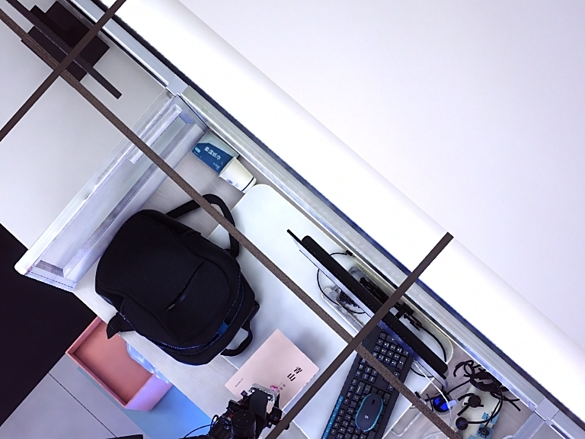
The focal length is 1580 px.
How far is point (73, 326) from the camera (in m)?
5.292
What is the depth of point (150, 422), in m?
5.214
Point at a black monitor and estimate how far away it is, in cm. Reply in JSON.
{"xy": [337, 277], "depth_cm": 396.7}
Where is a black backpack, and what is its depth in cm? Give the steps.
Position in the image: (187, 269)
Endpoints: (154, 209), (194, 365)
Apparent span = sqrt((194 - 154)^2 + (365 - 209)^2) = 161 px
Actual span ≈ 46.4 cm
Distance = focal length * actual span / apparent span = 1580 * 46.4 / 161 = 455.4 cm
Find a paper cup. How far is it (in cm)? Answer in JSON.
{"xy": [233, 174], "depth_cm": 443.8}
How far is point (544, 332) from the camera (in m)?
2.470
